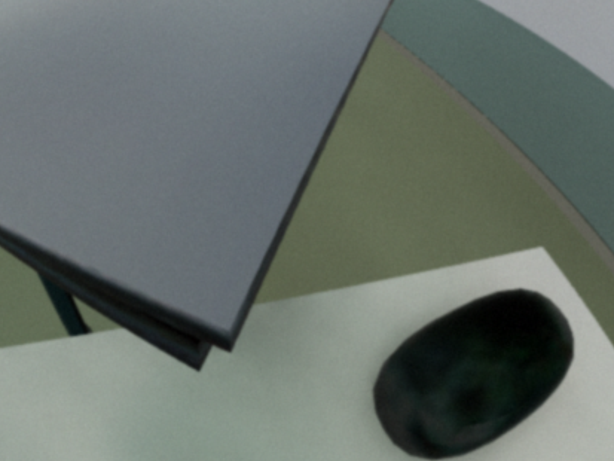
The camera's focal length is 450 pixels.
Operator: Quick one: depth of the point at 144,131?
(A) 30 cm
(B) 50 cm
(C) 19 cm
(D) 11 cm
Robot: (D)
Operator: Quick one: depth of the flat grey slab at 204,146?
(A) 24 cm
(B) 51 cm
(C) 11 cm
Robot: (C)
Operator: Quick one: depth of the point at 304,26?
(A) 11 cm
(B) 19 cm
Robot: (B)
Operator: Quick one: depth of the point at 63,192?
(A) 10 cm
(B) 19 cm
(C) 5 cm
(D) 36 cm
Robot: (A)
Operator: Quick one: depth of the point at 256,155?
(A) 5 cm
(B) 2 cm
(C) 11 cm
(D) 25 cm
Robot: (C)
Operator: Quick one: depth of the point at 86,130?
(A) 11 cm
(B) 8 cm
Robot: (A)
